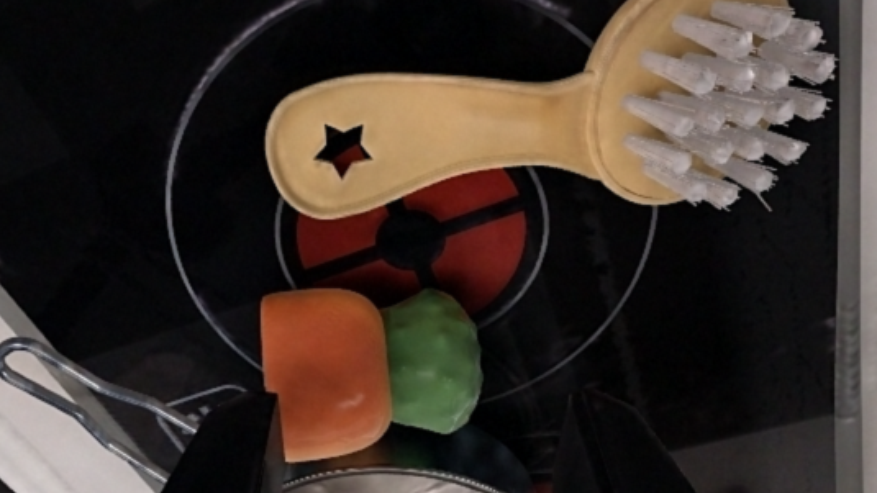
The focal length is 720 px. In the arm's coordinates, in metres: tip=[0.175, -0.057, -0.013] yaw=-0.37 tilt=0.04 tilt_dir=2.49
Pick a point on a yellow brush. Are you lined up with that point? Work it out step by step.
Yellow brush: at (699, 77)
Spot straight below the gripper: (411, 371)
Error right in the image ~ 0.041 m
Error up in the image ~ 0.061 m
Image right, in the arm's axes = (cos(yaw), sin(yaw)) = (cos(-0.37), sin(-0.37)) = (0.932, -0.362)
Image up, in the arm's axes = (-sin(yaw), cos(yaw)) = (0.362, 0.932)
Move = error right * image right + error up * image up = 0.041 * (0.932, -0.362) + 0.061 * (0.362, 0.932) = (0.060, 0.042) m
Target = tip + move = (0.175, -0.057) + (0.060, 0.042) = (0.235, -0.015) m
Length of the move = sqrt(0.060**2 + 0.042**2) = 0.073 m
Lined up (within 0.02 m)? 0.073 >= 0.02, so no
